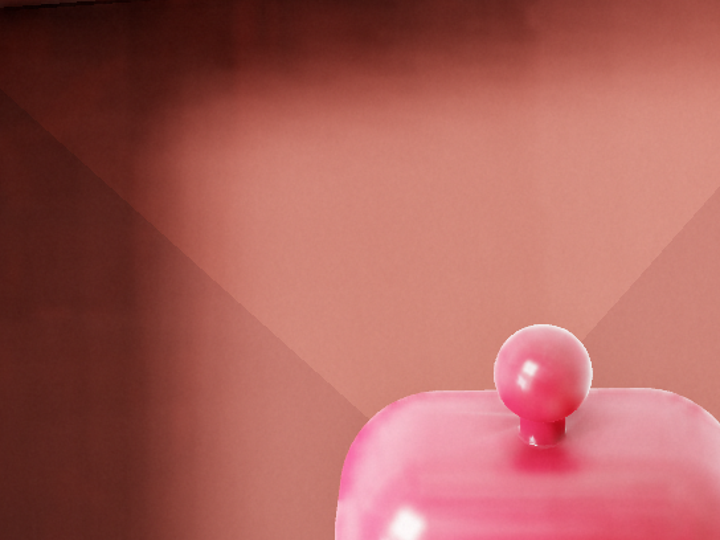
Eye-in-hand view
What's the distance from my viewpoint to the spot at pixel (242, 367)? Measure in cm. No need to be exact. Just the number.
15
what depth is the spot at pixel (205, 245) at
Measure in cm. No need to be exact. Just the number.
15
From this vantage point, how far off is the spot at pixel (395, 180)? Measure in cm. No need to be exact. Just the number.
15
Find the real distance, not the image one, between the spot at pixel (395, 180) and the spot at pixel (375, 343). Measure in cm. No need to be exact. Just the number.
2
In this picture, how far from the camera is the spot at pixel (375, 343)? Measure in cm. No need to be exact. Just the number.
15
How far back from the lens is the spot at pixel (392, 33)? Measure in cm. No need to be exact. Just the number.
15
